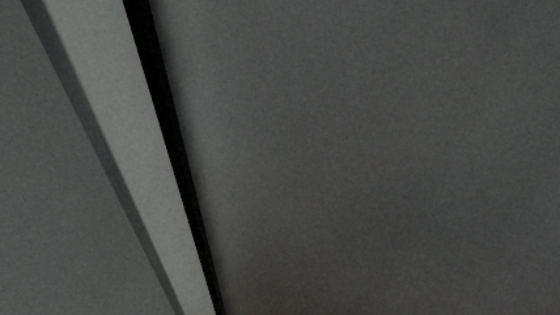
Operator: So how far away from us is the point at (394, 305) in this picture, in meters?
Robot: 0.772 m
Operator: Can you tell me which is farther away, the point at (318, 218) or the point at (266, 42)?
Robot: the point at (318, 218)
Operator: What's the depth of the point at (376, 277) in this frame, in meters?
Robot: 0.709 m
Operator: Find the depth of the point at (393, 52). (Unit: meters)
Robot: 0.376 m
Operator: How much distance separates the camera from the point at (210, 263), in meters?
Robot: 0.803 m
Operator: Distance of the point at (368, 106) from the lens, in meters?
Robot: 0.432 m
